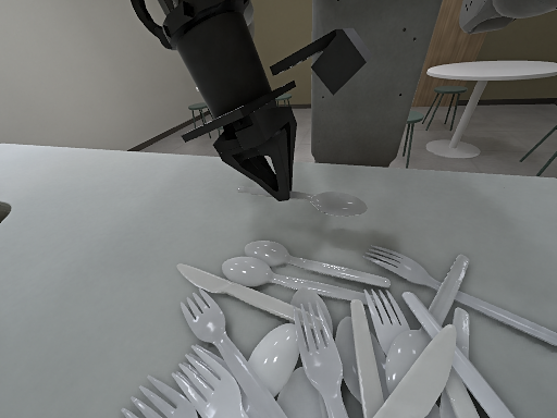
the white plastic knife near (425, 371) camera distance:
12.5 cm
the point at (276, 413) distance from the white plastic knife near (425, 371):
9.4 cm
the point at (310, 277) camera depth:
20.2 cm
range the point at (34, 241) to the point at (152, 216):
15.8 cm
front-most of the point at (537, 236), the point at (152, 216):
the point at (537, 236)
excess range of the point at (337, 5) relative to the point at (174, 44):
16.3 cm
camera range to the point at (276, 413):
11.9 cm
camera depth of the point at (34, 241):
28.5 cm
